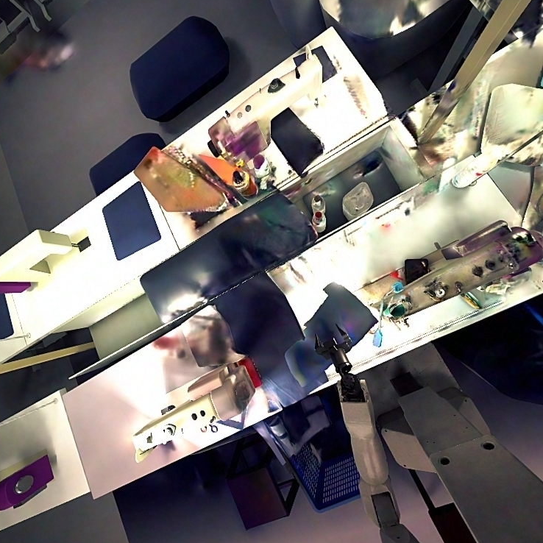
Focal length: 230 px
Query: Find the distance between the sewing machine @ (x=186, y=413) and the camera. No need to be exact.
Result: Roughly 36 inches from the viewpoint.
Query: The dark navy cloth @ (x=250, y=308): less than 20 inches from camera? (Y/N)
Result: N
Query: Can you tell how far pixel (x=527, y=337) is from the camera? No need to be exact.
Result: 39 inches from the camera.
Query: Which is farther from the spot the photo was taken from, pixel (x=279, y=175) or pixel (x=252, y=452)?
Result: Farther: pixel (x=252, y=452)
